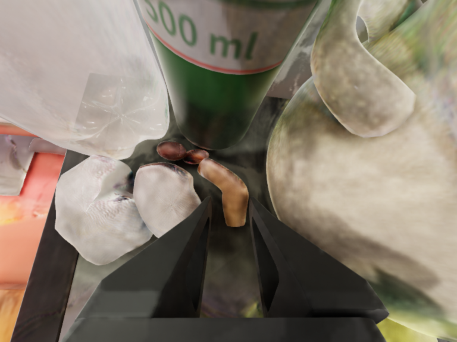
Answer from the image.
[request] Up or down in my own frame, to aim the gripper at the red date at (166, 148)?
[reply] The gripper should go up.
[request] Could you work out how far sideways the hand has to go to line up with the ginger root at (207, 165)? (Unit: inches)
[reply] Close to 0.7 inches to the left.
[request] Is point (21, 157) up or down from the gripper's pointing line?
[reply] Shift down.
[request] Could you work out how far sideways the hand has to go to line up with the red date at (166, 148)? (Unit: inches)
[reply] Close to 2.0 inches to the left.
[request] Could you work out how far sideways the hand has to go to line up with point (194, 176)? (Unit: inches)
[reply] Close to 1.3 inches to the left.
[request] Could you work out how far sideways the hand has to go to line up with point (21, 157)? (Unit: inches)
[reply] Close to 12.8 inches to the left.
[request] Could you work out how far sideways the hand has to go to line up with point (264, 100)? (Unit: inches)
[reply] Close to 1.5 inches to the right.
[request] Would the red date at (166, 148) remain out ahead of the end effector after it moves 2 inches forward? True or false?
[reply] False
